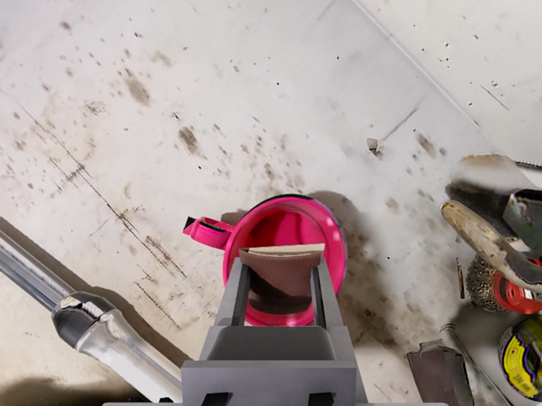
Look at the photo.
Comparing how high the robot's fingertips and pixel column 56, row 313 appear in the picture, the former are higher.
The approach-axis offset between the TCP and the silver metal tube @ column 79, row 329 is 7.4 cm.
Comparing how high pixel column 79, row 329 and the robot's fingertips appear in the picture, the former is lower.
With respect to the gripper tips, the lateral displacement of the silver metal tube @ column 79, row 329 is 19.4 cm left.
